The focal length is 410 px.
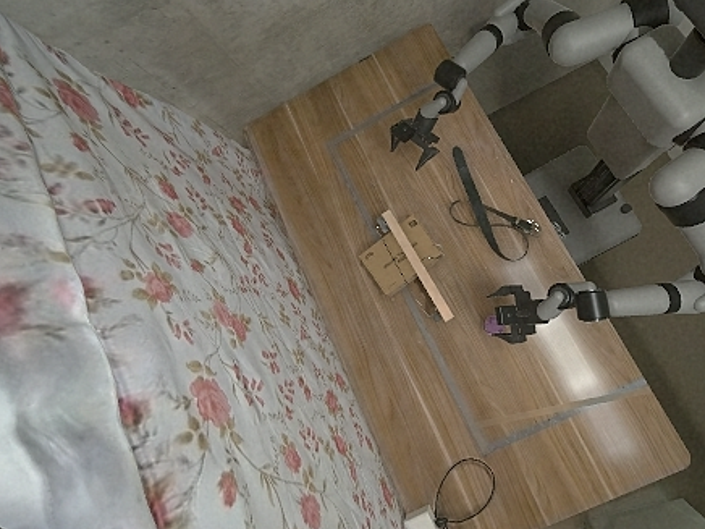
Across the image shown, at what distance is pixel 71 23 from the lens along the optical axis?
0.95 meters

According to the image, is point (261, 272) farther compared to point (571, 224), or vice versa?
point (571, 224)

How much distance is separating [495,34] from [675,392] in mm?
1725

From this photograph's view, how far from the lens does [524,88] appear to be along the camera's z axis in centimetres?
193.0

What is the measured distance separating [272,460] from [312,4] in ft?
3.62

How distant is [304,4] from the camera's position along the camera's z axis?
1083mm

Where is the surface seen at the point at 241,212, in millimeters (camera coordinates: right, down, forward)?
(-302, -154, 1195)

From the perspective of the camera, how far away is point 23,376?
484 mm

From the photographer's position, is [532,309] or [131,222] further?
[532,309]

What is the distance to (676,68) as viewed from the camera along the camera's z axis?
641 millimetres

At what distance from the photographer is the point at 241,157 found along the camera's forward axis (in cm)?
136.8

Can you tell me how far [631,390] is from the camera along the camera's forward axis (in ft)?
3.34

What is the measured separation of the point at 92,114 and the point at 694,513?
7.673 ft

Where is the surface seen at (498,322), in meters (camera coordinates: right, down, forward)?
(0.326, 0.123, 0.873)

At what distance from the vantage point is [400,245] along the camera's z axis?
3.815ft

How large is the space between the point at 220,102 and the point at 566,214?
146.2 cm

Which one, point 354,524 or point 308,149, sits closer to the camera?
point 354,524
